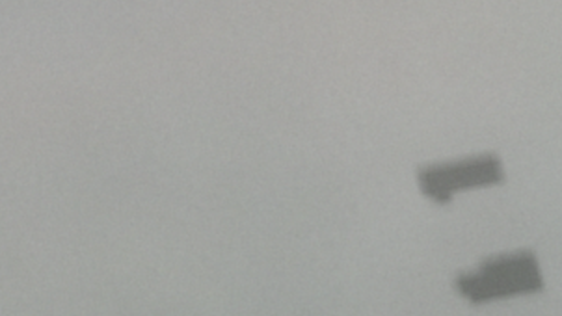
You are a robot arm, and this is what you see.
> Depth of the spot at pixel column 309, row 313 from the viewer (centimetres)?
13.8 centimetres.
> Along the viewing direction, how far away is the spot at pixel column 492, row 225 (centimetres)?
14.4 centimetres.
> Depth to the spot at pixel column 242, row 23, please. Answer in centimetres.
15.2 centimetres.
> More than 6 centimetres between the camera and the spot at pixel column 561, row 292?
Yes.
